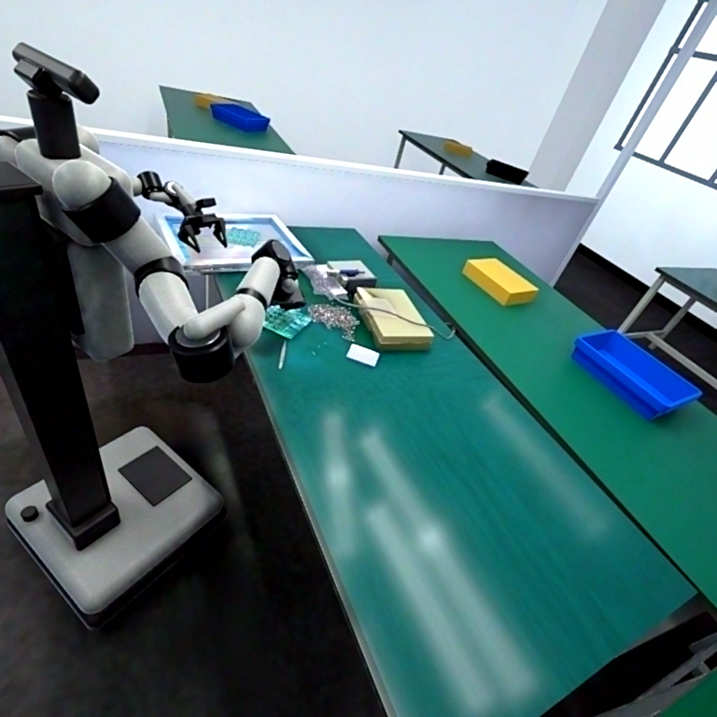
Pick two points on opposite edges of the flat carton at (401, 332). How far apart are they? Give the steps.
Real size ≈ 20.9 cm
Edge pixels: (372, 325), (432, 341)
Apparent size = √((432 − 372)² + (341 − 325)²) = 62 px
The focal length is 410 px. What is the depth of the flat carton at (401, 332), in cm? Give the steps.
Depth = focal length × real size ÷ apparent size = 410 × 20.9 ÷ 62 = 138.2 cm
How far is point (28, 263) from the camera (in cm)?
71.9
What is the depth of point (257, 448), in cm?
185.5
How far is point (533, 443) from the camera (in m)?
1.186
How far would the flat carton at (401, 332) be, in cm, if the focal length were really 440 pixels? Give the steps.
Depth = focal length × real size ÷ apparent size = 440 × 20.9 ÷ 62 = 148.3 cm
